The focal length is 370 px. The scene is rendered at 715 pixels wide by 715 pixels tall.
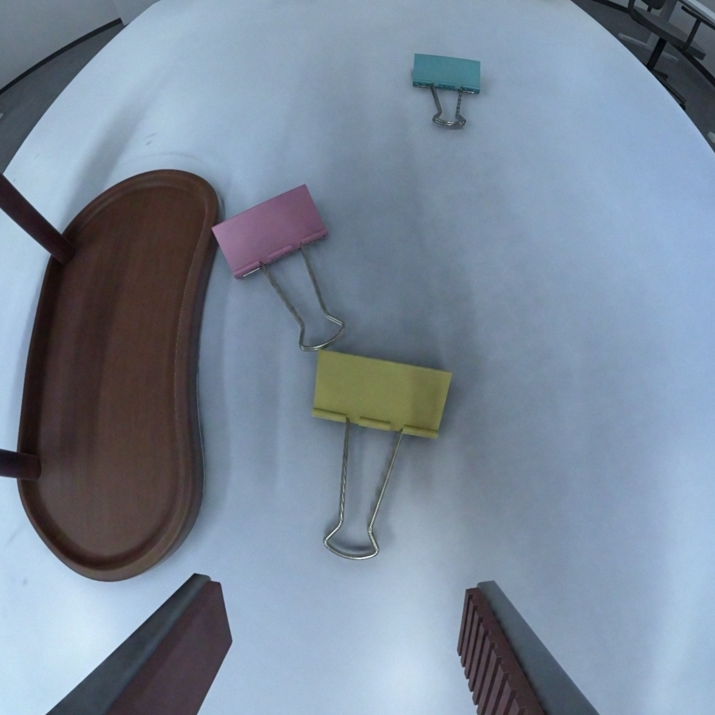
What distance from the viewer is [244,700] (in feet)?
0.359

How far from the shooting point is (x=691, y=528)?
118 mm

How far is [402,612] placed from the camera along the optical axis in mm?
123

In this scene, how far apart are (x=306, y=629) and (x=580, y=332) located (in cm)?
18.2

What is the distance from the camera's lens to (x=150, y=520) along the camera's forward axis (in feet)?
0.439

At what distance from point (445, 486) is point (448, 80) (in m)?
0.269

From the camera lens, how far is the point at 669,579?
111 millimetres

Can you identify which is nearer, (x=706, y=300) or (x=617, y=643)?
(x=617, y=643)

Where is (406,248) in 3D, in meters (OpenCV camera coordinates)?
(0.024, -0.053, 0.173)

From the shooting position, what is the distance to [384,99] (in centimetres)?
21.6

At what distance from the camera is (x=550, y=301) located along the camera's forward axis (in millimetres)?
160

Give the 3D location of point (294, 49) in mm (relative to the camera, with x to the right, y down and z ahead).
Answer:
(-61, -287, 255)

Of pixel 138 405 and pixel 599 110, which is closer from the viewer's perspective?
pixel 138 405

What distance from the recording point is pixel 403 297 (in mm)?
165

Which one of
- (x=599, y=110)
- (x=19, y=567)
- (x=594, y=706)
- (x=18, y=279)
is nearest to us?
(x=594, y=706)

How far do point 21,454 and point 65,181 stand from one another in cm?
23.7

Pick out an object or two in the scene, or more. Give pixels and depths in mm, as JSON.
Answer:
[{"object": "teal binder clip", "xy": [464, 72], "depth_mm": 208}, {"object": "pink binder clip", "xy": [280, 231], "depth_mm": 168}, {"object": "wooden key rack", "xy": [105, 518], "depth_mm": 134}, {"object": "yellow binder clip", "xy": [344, 380], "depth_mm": 139}]

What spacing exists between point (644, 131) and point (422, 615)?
0.386 metres
